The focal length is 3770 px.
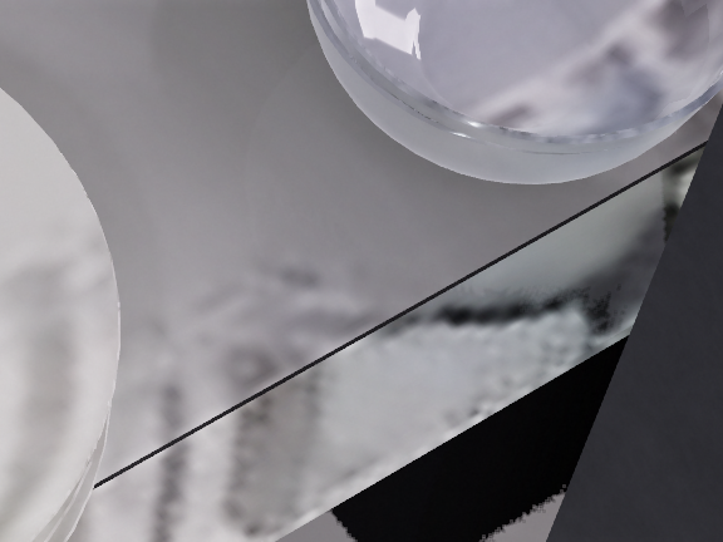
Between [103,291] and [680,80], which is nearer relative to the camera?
[103,291]

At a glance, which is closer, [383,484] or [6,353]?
[6,353]

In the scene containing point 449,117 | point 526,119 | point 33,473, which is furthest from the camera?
point 526,119

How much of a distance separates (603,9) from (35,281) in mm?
249

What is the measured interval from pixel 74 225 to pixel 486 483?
0.202m

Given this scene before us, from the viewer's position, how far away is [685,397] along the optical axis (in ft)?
3.753

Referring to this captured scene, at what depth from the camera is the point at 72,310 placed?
1.119 meters

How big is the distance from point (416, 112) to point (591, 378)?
123mm

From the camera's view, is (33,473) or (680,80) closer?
(33,473)

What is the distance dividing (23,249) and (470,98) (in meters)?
0.191

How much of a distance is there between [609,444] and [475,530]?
0.365ft

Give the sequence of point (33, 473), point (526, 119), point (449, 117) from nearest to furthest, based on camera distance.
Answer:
point (33, 473)
point (449, 117)
point (526, 119)

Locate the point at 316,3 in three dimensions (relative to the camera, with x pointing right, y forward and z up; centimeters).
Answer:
(-1.4, 120.2, 8.5)

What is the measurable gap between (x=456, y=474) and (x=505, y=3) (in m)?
0.163

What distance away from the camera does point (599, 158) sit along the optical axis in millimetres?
1196

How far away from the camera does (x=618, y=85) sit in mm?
1255

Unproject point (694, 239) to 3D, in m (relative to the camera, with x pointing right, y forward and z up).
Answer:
(0.097, 1.098, 0.009)

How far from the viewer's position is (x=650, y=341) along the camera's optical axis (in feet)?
3.761

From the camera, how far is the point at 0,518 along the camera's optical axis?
1.077 metres

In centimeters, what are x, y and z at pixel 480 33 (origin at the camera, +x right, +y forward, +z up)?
(4.0, 126.9, 8.0)

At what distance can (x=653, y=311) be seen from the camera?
1137 mm

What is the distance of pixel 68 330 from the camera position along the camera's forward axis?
1.115 meters

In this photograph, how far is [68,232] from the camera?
113.2 centimetres
